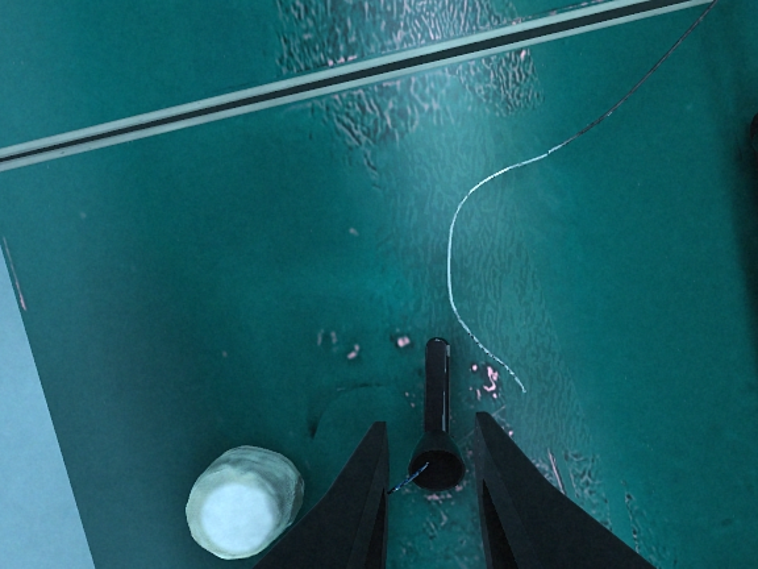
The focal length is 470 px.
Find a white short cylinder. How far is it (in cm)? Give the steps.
Location: (248, 519)
Endpoints: (208, 466), (277, 535)
Apparent span = sqrt((277 - 208)^2 + (535 - 466)^2) = 98 px
Actual span ≈ 2.4 cm
Distance = focal length * actual span / apparent span = 470 * 2.4 / 98 = 11.5 cm
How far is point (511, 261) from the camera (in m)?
0.119
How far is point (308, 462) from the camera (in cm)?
12.4
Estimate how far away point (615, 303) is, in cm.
11.9
